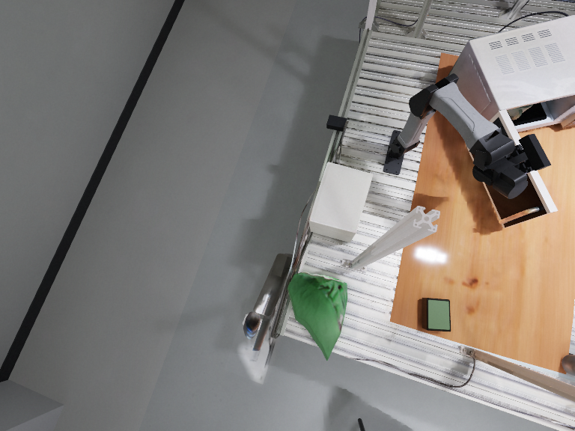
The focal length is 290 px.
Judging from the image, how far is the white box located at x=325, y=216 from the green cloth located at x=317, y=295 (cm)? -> 29.6
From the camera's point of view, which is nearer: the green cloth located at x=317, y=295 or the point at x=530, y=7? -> green cloth located at x=317, y=295
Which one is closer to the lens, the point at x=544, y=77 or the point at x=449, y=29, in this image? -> point at x=544, y=77
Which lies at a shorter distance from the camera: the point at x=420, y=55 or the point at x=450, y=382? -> point at x=450, y=382
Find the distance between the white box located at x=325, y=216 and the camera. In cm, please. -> 102.0
